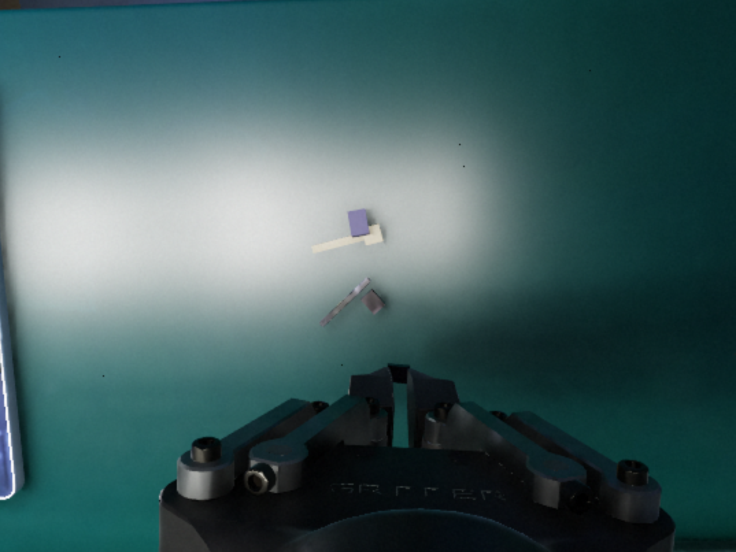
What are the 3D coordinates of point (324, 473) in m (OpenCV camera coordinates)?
(-0.009, 0.039, 0.129)

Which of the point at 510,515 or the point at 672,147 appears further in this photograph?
the point at 672,147

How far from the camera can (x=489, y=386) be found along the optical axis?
266 millimetres

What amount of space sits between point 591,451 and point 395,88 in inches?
6.45

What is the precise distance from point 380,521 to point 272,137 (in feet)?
0.620

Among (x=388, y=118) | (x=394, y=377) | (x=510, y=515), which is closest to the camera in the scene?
(x=510, y=515)

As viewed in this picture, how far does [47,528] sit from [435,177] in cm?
21.8

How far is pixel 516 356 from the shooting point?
264mm

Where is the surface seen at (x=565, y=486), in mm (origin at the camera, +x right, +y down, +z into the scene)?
(35, 38, 117)

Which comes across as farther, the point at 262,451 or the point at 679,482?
the point at 679,482

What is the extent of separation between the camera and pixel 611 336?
0.860ft

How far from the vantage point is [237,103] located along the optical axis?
251mm

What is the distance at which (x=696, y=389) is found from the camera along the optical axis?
26.5 cm

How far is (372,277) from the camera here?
261 mm

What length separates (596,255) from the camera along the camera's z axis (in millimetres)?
257

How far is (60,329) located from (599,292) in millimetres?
217

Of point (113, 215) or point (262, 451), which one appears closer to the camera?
point (262, 451)

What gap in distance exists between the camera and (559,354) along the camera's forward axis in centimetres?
26.4

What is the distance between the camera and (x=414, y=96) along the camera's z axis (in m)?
0.250

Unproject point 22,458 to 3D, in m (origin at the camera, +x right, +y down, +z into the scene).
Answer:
(-0.143, 0.075, 0.275)

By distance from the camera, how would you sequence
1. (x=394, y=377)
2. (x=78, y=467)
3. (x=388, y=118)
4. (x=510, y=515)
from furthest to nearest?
(x=78, y=467), (x=388, y=118), (x=394, y=377), (x=510, y=515)

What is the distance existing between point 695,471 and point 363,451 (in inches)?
7.60

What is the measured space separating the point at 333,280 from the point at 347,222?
0.024m
